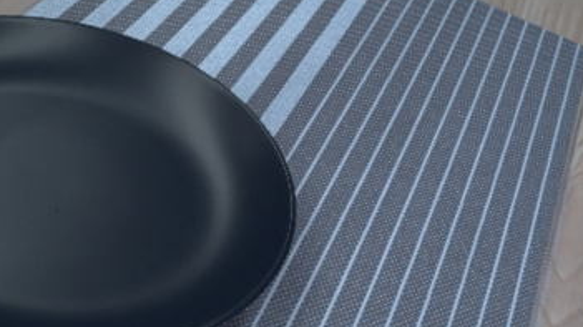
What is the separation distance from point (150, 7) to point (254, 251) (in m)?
0.211

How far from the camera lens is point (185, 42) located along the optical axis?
564mm

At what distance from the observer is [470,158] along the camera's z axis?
558mm

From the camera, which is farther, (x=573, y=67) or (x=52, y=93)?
(x=573, y=67)

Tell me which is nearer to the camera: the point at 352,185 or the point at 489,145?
the point at 352,185

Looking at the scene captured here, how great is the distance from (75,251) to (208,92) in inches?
4.76

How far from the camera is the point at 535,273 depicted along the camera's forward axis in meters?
0.499

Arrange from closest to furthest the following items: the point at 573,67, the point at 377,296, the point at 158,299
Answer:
1. the point at 158,299
2. the point at 377,296
3. the point at 573,67

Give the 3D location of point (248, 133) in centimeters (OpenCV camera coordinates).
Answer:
(-2.0, -1.4, 48.0)

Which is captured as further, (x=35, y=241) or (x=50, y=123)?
(x=50, y=123)

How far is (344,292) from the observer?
1.476 feet

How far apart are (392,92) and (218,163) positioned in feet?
0.499

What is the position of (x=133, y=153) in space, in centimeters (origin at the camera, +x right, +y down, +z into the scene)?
(-7.3, -0.5, 46.6)

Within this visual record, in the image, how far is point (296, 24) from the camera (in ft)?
2.013

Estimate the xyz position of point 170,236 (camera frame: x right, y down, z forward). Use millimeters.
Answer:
(-52, 31, 431)

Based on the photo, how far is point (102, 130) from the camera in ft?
1.548

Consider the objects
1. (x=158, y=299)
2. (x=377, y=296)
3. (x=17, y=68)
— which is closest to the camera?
(x=158, y=299)

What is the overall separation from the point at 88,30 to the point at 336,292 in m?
0.181

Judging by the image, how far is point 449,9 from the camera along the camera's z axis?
685 millimetres

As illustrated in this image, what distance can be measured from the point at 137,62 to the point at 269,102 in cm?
7.9

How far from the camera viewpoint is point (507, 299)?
478 mm

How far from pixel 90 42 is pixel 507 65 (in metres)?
0.279

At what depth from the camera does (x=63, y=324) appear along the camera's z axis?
377 millimetres
